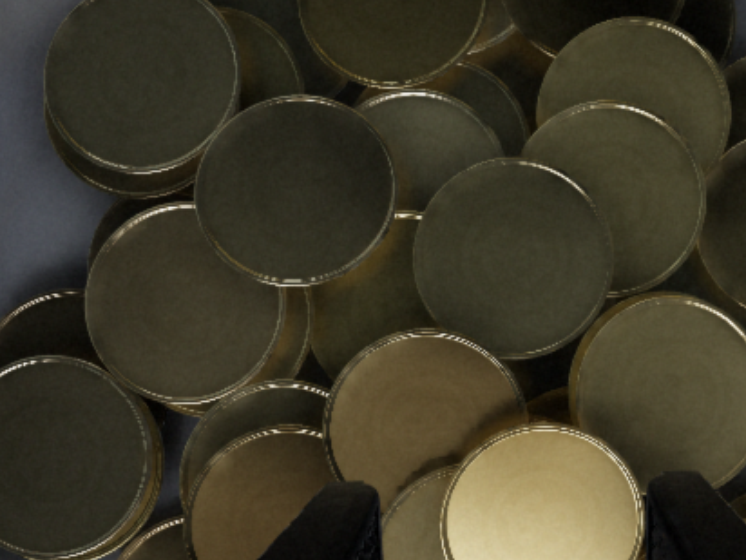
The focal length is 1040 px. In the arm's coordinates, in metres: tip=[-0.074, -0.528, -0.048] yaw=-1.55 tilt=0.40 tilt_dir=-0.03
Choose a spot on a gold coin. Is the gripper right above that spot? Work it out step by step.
Gold coin: at (573, 526)
Where the gripper would land: (511, 479)
Offset right in the image ≈ 0.010 m
Offset up in the image ≈ -0.008 m
Image right, in the arm's axes = (cos(yaw), sin(yaw)) = (cos(-1.55), sin(-1.55)) = (0.021, -1.000)
Image up, in the arm's axes = (-sin(yaw), cos(yaw)) = (1.000, 0.021)
Move = offset right · image right + offset up · image up = 0.010 · (0.021, -1.000) + (-0.008) · (1.000, 0.021) = (-0.008, -0.010) m
New position = tip + move = (-0.074, -0.528) + (-0.008, -0.010) = (-0.082, -0.538) m
Length of the move = √((-0.008)² + (-0.010)²) = 0.013 m
Lined up (within 0.02 m)? 0.013 < 0.02, so yes
